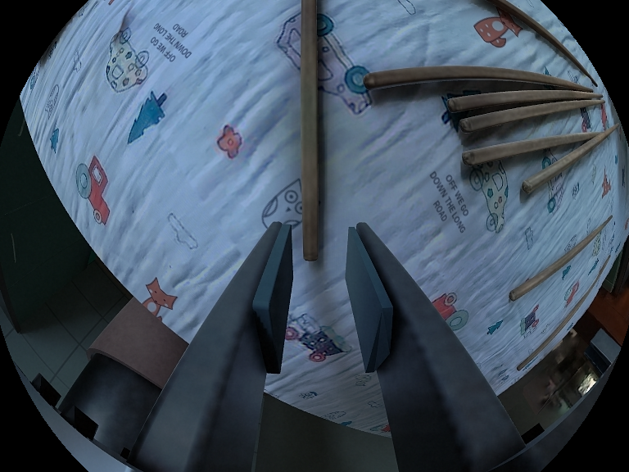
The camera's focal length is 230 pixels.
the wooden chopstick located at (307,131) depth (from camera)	0.080 meters
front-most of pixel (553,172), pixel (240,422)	pixel (240,422)
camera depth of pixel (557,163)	0.080 meters
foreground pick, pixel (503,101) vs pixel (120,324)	pixel (503,101)
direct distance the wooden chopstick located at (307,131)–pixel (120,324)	0.270 meters
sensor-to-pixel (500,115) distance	0.073 meters
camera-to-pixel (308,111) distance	0.077 meters
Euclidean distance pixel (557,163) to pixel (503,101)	0.069 meters
